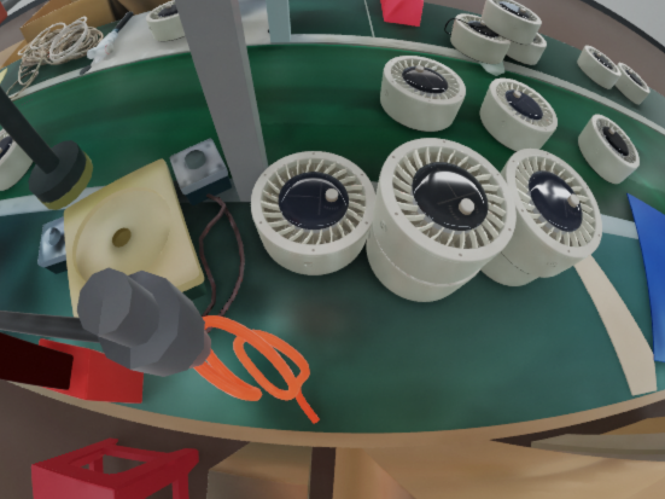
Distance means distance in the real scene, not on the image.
- What's the distance between the spot at [436, 105] and the spot at [275, 456]? Don't use digits.
- Fifty-six centimetres
- Range to the spot at [614, 482]? Don't use digits.
- Sixteen centimetres
- the spot at [436, 105] vs the spot at [360, 104], which is further away
- The spot at [360, 104]
- Give me the range from the camera to the spot at [403, 487]. Don't use digits.
- Twenty-five centimetres
- How far is the spot at [109, 219] from where the picture was taken? Don't use digits.
- Thirty-seven centimetres
